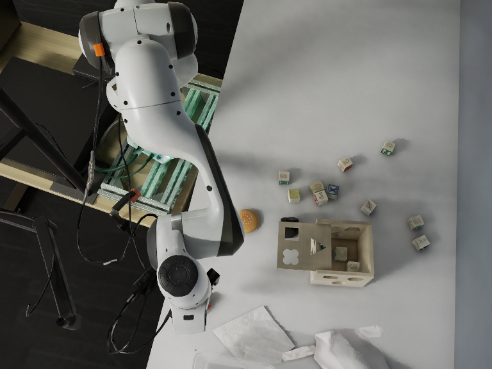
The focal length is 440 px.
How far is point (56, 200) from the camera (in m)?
2.461
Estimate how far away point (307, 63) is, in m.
1.491
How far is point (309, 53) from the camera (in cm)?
150.6
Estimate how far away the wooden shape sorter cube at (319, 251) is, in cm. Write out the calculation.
Actual size ~ 23.6 cm
Edges: (277, 249), (373, 255)
Size in the image = sqrt((373 - 277)**2 + (255 - 249)**2) = 96 px
Distance = focal length * actual size / size in the image = 440 * 23.6 / 96 = 108.2 cm
